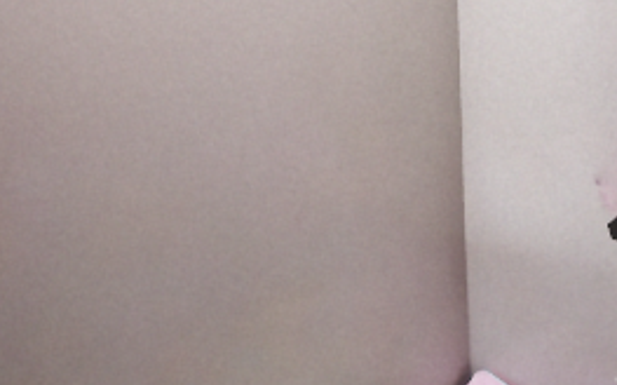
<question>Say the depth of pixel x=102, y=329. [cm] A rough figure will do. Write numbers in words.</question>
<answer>sixty-two centimetres</answer>
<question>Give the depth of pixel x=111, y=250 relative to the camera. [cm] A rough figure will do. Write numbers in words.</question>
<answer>sixty-two centimetres</answer>
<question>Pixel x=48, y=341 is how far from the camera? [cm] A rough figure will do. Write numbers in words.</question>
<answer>fifty-nine centimetres</answer>
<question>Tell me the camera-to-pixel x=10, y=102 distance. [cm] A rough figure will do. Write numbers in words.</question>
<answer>fifty-seven centimetres</answer>
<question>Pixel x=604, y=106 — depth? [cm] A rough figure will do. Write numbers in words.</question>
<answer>sixty-six centimetres</answer>
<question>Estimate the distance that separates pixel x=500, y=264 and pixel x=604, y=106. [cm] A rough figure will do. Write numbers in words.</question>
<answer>thirty centimetres</answer>
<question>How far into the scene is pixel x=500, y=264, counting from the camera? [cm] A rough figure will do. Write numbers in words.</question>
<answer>eighty-three centimetres</answer>
